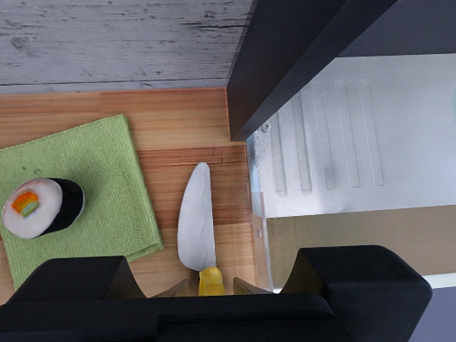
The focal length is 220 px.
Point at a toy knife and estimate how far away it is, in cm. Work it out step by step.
Pixel: (197, 226)
Endpoints: (177, 233), (212, 228)
Size in the image = sqrt((212 - 177)^2 + (233 - 228)^2) = 35 px
Real size ≈ 2.5 cm
Distance = focal length * real size / size in the image = 220 * 2.5 / 35 = 15.7 cm
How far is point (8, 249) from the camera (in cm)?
14.7
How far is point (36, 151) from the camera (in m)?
0.155
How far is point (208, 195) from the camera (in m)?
0.157
